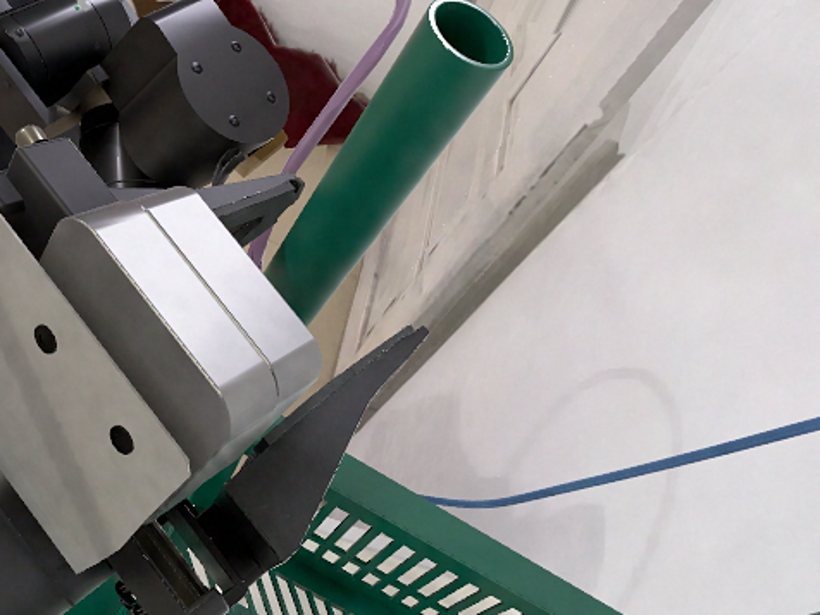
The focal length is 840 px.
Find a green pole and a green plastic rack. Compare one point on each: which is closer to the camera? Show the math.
Green pole: at (405, 119), depth ≈ 18.0 cm
Green plastic rack: at (417, 519), depth ≈ 32.5 cm
Depths: 18.0 < 32.5
Closer: green pole
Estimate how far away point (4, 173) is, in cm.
13.9
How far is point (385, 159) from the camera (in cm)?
19.0
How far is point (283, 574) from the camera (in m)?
0.35
